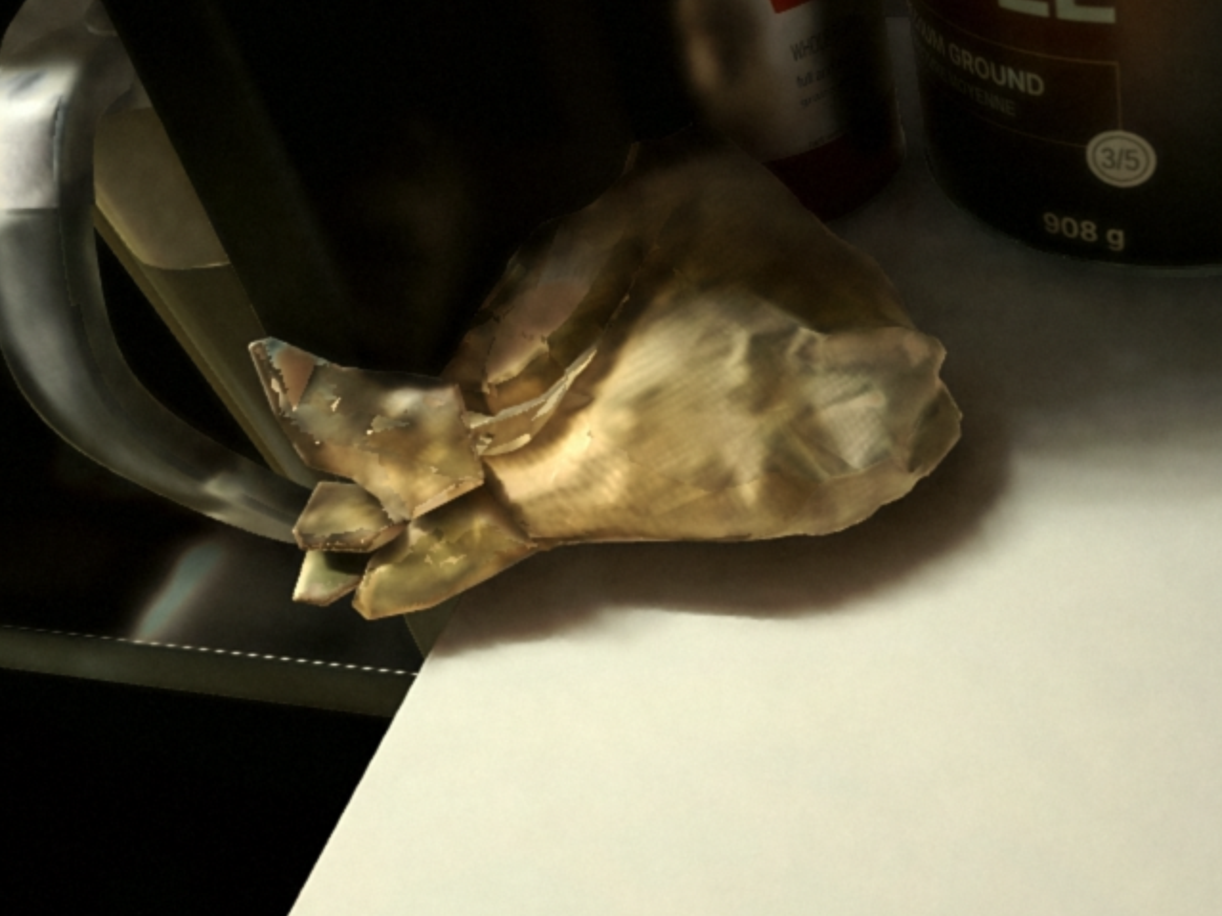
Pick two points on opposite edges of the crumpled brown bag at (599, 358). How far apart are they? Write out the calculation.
Real size ≈ 15.6 cm
Edges: (277, 419), (902, 301)
Size in the image = √((902 − 277)² + (419 − 301)²) = 636 px
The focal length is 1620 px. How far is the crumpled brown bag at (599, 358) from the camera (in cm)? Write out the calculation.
Distance = focal length × real size / size in the image = 1620 × 15.6 / 636 = 39.7 cm
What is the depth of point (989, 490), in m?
0.41
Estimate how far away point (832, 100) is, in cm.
48.6
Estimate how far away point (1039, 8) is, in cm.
42.3
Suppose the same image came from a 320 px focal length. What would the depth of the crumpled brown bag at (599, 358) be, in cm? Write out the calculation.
Distance = focal length × real size / size in the image = 320 × 15.6 / 636 = 7.8 cm
